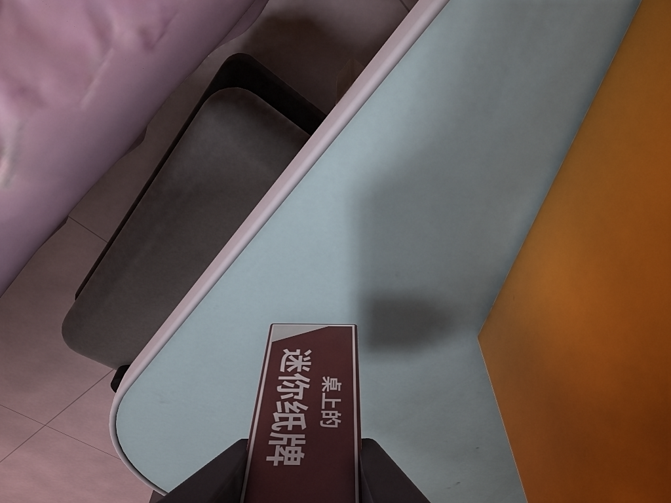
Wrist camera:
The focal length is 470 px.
Seen from the camera, the point at <476, 44> lies at a depth of 9.6 centimeters.
Relative to the camera, the point at <29, 434> sits at a depth of 116.1 centimeters.
Taking the point at <558, 157> as the reference, the point at <415, 343> is farther away by 3.9 centimeters.
In the real scene, the point at <632, 242> and the point at <519, 307> are separated by 4.1 centimeters, point to point.
In the real scene, the point at <594, 390> and the point at <29, 434> are separated by 140.8 centimeters, point to point.
A string stretched from the point at <415, 343> to the point at <558, 157> would measure 7.0 centimeters.
Depth-wise, of the point at <519, 307> and the point at <594, 390>, the nearer is the point at <594, 390>.
